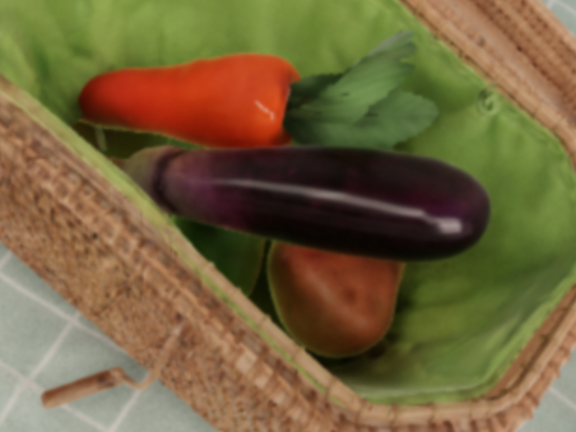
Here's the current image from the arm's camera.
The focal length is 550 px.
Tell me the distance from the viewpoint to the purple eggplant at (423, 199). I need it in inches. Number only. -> 8.7
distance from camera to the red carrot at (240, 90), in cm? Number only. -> 23.8
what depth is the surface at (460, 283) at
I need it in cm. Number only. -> 27.8
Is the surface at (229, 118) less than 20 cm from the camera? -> no
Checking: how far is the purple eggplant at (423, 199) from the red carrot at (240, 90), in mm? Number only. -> 84
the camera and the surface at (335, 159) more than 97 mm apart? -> yes
